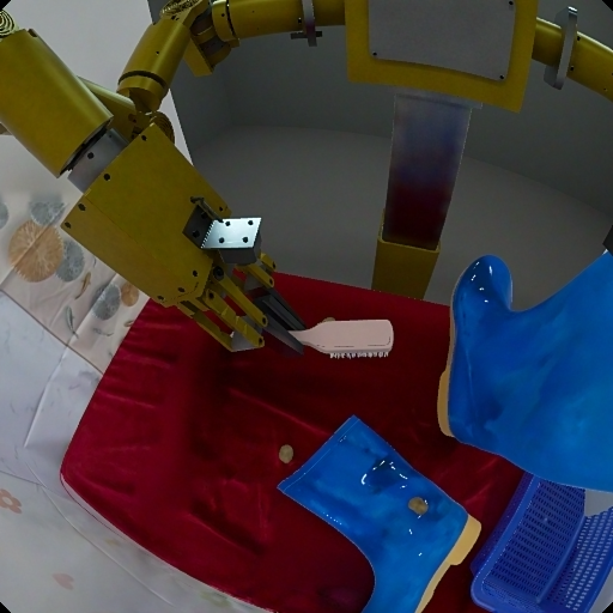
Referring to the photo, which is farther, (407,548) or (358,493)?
(358,493)

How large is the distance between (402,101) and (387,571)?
28.51 inches

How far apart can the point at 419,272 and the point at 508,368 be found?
1.806 ft

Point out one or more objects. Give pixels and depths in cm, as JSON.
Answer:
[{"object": "blue plastic basket", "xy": [483, 574], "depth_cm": 20.2}, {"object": "pink brush", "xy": [354, 339], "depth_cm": 28.3}, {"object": "blue garden boot", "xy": [349, 489], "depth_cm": 36.3}]

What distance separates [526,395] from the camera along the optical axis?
15.9 cm

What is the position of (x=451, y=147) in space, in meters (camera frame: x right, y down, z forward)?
(0.272, -0.296, 0.446)

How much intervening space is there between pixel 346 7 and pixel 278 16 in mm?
120

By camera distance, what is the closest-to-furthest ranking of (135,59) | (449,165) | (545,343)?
(545,343) → (135,59) → (449,165)

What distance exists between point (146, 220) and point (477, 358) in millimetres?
295

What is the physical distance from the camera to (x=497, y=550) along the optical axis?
217mm

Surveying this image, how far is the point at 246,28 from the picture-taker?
34.4 centimetres

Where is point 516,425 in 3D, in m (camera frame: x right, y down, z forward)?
(0.145, 0.082, 0.154)

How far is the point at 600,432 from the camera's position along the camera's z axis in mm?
86

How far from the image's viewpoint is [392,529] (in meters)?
0.299

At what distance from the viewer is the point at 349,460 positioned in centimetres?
39.7

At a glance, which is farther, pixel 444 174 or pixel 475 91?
pixel 444 174

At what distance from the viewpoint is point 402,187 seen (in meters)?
0.554

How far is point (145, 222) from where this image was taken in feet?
0.460
